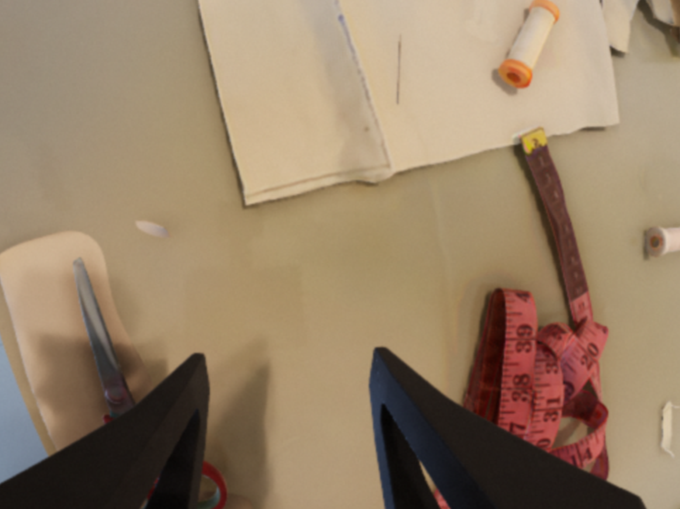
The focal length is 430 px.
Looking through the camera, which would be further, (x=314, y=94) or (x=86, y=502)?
(x=314, y=94)

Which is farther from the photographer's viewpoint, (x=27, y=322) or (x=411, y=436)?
(x=27, y=322)

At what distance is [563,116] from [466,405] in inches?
6.65

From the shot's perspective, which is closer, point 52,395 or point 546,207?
point 52,395

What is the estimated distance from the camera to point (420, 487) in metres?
0.088

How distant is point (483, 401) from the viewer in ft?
0.712

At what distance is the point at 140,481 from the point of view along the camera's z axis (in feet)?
0.184

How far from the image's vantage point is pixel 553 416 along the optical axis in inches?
7.60

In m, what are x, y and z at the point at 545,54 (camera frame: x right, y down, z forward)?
(0.124, -0.112, 0.213)

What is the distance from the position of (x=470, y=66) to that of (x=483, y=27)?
0.028 meters

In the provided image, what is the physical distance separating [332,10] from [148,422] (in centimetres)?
18.6

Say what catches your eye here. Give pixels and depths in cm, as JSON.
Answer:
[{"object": "red scissors", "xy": [107, 366], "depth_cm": 16.3}, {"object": "pink measuring tape", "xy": [549, 384], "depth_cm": 19.6}, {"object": "cream thread spool", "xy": [545, 13], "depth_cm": 19.4}]

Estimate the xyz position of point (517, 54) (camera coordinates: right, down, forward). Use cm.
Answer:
(9.5, -10.0, 19.3)

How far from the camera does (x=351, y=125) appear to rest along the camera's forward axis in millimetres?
190

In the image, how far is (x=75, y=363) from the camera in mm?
168

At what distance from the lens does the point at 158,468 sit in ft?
0.212

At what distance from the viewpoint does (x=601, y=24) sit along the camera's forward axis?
21.7 cm

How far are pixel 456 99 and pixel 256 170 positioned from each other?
0.106 meters
